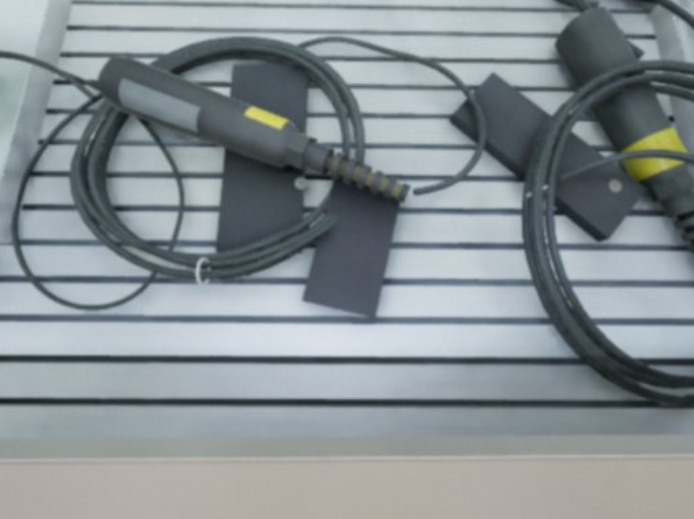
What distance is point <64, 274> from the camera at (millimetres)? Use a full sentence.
The camera is separated from point <64, 274> by 271 millimetres.
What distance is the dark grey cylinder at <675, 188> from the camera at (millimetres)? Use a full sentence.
The camera is separated from the dark grey cylinder at <675, 188> by 237 millimetres.
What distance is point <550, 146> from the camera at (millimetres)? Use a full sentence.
The camera is separated from point <550, 146> by 228 millimetres.
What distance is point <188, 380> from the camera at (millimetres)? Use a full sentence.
The camera is separated from point <188, 380> by 251 millimetres.
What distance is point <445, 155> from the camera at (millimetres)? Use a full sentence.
The camera is separated from point <445, 155> by 278 millimetres.
